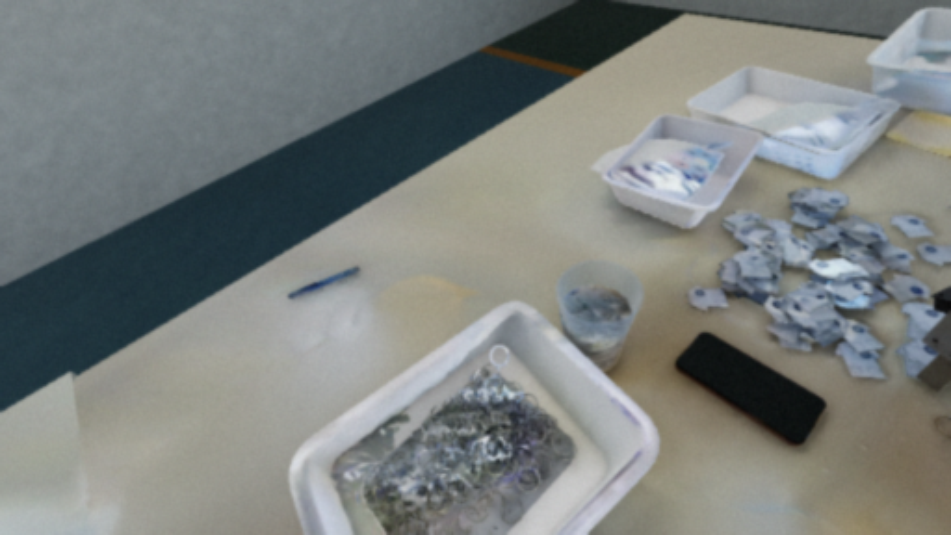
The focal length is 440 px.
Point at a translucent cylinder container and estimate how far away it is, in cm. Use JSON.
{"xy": [602, 311], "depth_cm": 52.9}
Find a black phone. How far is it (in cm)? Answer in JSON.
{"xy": [751, 394], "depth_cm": 50.9}
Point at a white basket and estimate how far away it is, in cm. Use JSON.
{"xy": [808, 127], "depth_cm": 78.9}
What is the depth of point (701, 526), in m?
0.439
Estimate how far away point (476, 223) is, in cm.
81.7
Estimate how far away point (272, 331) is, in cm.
70.9
